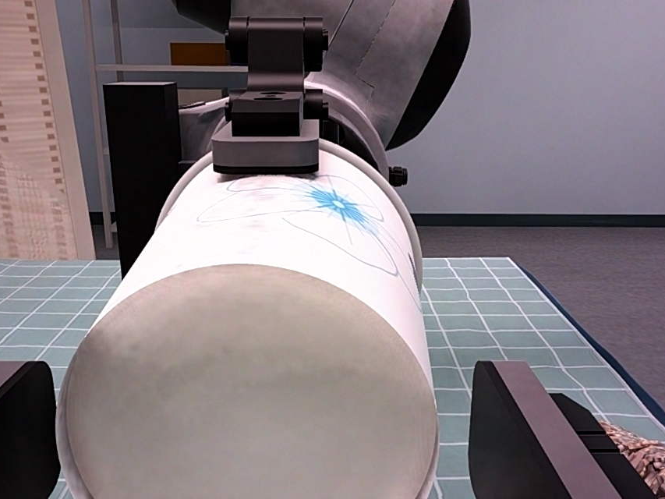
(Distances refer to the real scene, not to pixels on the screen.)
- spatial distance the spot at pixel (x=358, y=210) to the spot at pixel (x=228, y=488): 5.6 centimeters
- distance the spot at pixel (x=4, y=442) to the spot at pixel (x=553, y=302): 70.6 centimeters
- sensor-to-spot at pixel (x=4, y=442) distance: 8.5 centimeters
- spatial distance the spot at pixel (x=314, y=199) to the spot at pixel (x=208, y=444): 4.7 centimeters
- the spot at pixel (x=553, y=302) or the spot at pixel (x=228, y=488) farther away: the spot at pixel (x=553, y=302)
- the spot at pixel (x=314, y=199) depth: 11.7 centimeters
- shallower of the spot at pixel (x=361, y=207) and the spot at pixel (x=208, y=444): the spot at pixel (x=208, y=444)
